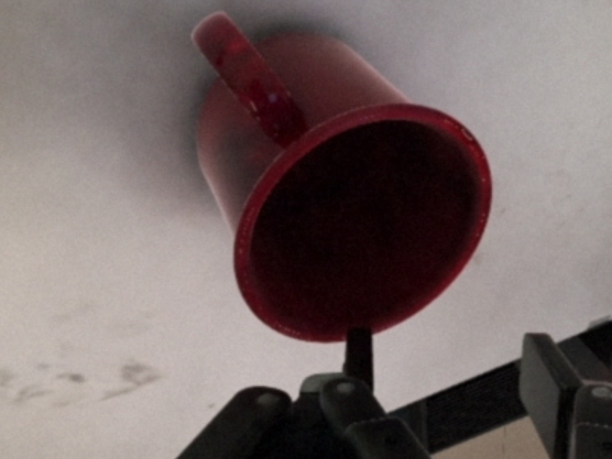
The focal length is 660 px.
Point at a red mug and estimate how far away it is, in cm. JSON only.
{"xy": [340, 186], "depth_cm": 32.7}
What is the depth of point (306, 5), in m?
0.272
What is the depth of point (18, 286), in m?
0.301
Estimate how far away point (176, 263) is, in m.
0.324
